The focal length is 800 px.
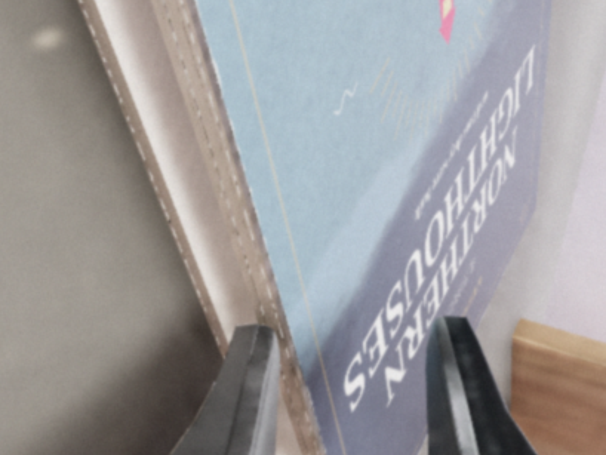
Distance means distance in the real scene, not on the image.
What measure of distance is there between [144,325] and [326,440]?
4.9 cm

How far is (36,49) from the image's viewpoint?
0.313 ft

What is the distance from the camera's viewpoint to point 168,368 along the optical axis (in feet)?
0.443

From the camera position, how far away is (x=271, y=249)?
0.381ft

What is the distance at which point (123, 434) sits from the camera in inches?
5.05

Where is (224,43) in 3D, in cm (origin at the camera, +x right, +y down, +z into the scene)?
(-0.9, -2.1, 9.4)

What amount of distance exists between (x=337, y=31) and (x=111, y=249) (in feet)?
0.149

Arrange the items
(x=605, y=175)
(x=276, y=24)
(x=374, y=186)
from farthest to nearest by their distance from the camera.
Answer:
(x=605, y=175)
(x=374, y=186)
(x=276, y=24)

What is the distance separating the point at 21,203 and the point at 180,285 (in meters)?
0.038

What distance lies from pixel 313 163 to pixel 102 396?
0.048 m

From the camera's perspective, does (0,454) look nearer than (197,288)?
Yes

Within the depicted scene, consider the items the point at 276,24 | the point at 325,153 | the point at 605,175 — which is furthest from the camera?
the point at 605,175

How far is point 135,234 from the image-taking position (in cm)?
11.9

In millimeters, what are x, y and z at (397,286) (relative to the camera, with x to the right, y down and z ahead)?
(21, 13, 171)

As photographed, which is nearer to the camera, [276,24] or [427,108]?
[276,24]

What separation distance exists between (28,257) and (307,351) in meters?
0.052

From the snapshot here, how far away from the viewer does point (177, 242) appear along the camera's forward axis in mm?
128

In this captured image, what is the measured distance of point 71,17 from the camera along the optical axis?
0.099m

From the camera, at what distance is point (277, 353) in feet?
0.417

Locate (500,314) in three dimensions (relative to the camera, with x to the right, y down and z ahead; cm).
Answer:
(9.1, 4.0, 36.4)

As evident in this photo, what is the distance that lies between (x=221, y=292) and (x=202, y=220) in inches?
0.64

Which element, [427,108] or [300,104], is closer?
[300,104]

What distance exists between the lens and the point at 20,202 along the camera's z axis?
0.098 meters
